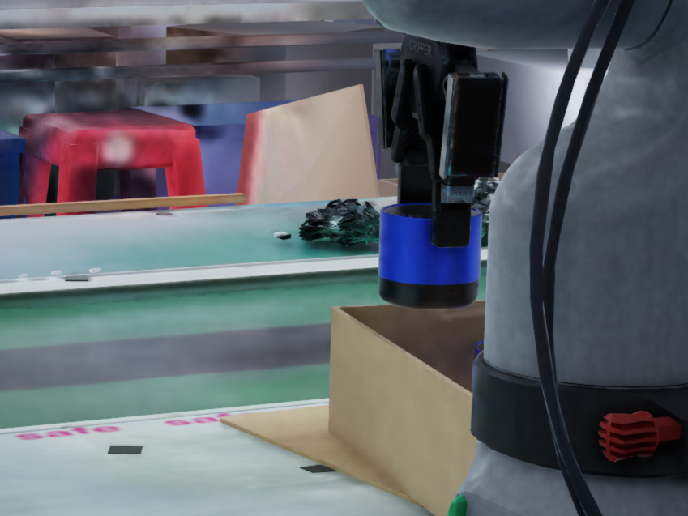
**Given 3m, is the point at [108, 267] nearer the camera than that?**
Yes

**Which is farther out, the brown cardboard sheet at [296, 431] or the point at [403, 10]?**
The brown cardboard sheet at [296, 431]

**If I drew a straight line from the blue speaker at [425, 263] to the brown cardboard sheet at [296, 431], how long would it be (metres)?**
0.16m

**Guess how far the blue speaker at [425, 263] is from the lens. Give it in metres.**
1.65m

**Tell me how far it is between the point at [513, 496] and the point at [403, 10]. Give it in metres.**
0.22m

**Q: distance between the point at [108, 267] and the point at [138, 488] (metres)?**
0.71m

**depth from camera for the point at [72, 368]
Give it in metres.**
1.98m

